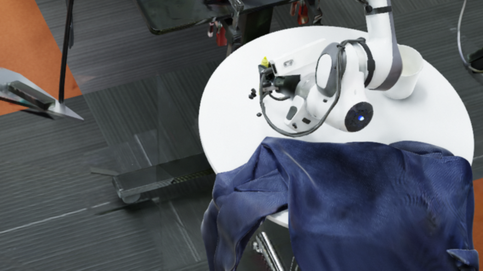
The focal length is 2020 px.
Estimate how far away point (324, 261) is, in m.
4.201
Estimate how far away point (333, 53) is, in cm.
408.4
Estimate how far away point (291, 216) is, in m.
4.190
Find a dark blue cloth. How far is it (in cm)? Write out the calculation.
Location: (425, 199)
Endpoints: (210, 203), (474, 203)
Size in the image = 474 − 210 = 264 px
Real size ≈ 56.4 cm
Distance from the camera = focal length × real size ÷ size in the image = 2020 × 56.4 ÷ 264 = 431.5 cm
